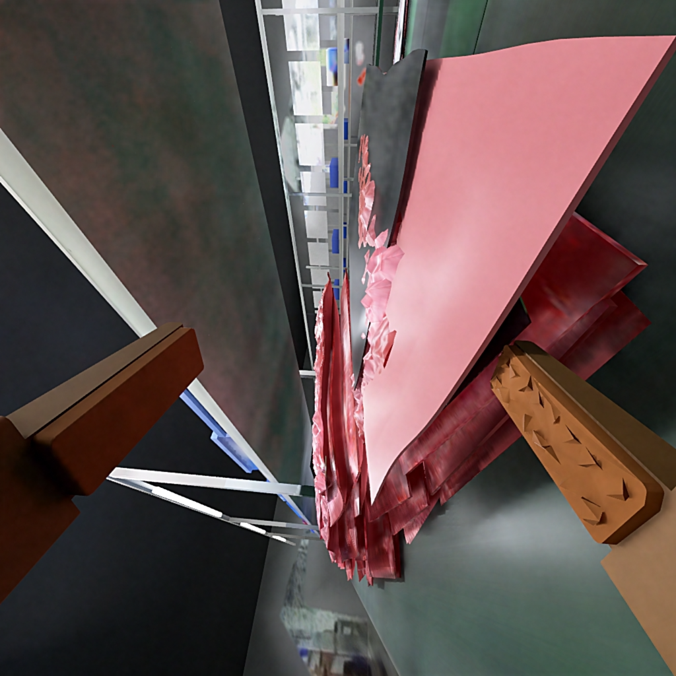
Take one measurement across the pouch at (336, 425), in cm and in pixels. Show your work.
Physical span ≈ 28.7 cm
Endpoints: (336, 300), (337, 520)
Span in the image = √((337 − 336)² + (520 − 300)²) = 220 px
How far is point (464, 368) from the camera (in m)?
0.064
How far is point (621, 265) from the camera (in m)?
0.064
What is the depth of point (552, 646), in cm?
9.5
